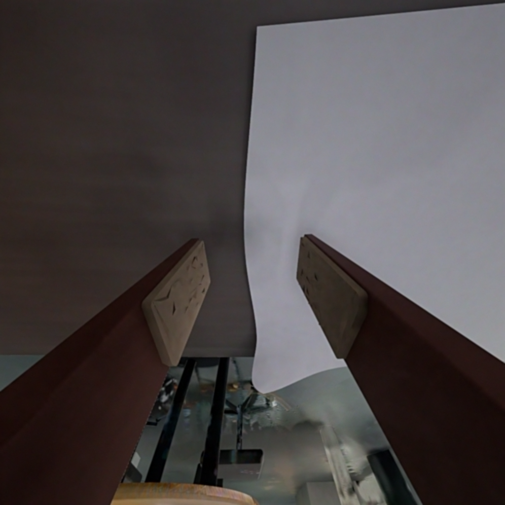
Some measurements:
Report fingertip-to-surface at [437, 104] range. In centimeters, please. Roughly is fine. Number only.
10
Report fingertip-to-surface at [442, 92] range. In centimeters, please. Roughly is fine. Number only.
10
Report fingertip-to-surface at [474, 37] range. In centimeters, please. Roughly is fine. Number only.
12
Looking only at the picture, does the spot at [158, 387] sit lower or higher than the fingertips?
lower
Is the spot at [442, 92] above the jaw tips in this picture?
yes
